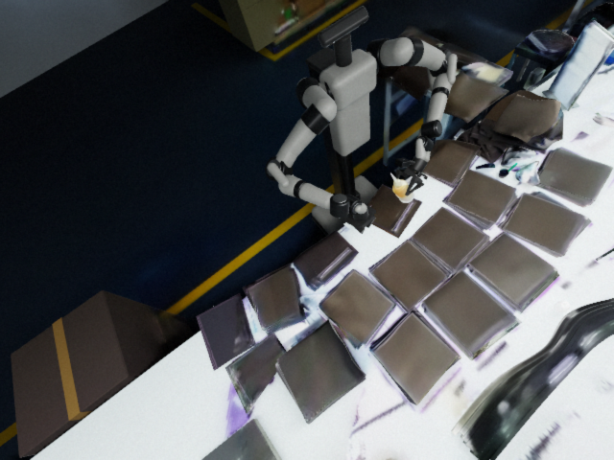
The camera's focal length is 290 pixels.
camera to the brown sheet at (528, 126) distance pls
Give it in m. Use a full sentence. From the lens, the brown sheet at (528, 126) is about 1.20 m away.
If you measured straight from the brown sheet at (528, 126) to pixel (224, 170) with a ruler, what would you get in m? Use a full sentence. The straight-line distance between the brown sheet at (528, 126) and pixel (224, 170) is 2.25 m.
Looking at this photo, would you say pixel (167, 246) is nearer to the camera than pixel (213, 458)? No
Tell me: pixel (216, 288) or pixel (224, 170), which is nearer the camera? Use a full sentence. Of pixel (216, 288) and pixel (224, 170), the one in front from the camera's view is pixel (216, 288).
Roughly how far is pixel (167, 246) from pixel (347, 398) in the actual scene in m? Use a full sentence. Pixel (167, 246) and pixel (347, 398) sit about 1.97 m from each other.
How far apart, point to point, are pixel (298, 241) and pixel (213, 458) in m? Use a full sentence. The direct distance between pixel (298, 241) and pixel (213, 458) works out to 1.40 m.
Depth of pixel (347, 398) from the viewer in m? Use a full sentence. The distance from the camera to pixel (347, 398) comes out to 0.99 m.
